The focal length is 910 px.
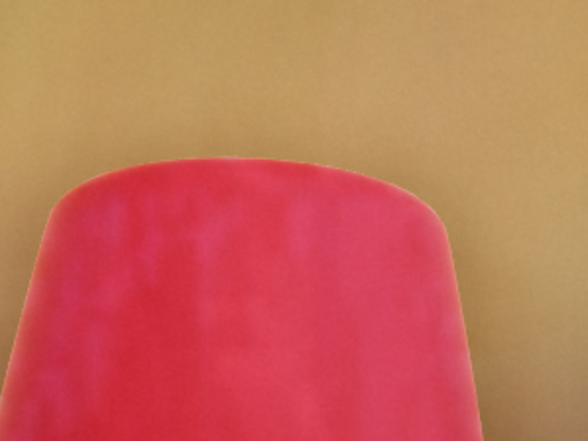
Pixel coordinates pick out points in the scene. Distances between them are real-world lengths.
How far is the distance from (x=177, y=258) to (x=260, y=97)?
0.07 m

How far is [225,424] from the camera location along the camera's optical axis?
0.09m

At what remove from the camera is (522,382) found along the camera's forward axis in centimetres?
14.9

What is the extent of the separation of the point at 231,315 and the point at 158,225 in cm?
1.3

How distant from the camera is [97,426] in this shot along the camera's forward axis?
9.1 cm

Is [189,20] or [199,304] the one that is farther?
[189,20]

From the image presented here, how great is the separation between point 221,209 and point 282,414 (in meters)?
0.02

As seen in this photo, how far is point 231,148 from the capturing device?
0.15 metres

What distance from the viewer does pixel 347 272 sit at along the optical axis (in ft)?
0.32

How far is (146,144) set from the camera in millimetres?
154

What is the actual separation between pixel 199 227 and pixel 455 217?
0.07 m

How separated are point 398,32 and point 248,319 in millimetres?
80

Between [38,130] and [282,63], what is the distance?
4.3cm

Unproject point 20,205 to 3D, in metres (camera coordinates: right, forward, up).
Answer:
(-0.046, 0.153, 0.002)

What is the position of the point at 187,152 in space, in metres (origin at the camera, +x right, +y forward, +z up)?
(-0.018, 0.154, 0.011)

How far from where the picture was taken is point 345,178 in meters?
0.10

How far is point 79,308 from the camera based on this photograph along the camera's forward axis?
0.10m

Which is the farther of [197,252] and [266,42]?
[266,42]

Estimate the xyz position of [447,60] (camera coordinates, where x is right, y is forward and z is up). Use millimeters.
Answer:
(26, 156, 27)

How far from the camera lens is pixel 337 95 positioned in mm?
155

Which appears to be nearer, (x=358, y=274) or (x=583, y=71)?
(x=358, y=274)
